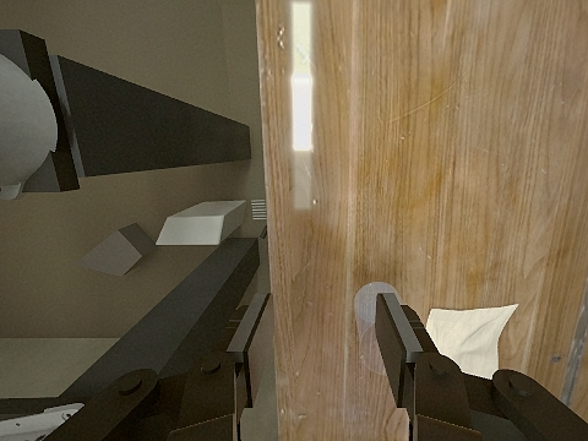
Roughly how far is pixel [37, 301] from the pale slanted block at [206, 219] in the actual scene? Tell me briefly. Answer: Just about 117.4 centimeters.
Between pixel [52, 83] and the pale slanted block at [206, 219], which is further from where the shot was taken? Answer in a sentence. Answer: It would be the pale slanted block at [206, 219].
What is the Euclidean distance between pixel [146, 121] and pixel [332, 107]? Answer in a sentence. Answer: My estimate is 35.1 centimeters.
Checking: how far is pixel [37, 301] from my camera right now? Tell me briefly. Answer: 150.5 centimeters from the camera.
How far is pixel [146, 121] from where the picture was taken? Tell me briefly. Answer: Around 50.1 centimeters.
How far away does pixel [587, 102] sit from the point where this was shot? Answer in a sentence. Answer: It's about 28.7 centimeters away.
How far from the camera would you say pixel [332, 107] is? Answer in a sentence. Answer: It's about 32.2 centimeters away.
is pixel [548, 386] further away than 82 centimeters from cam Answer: No.
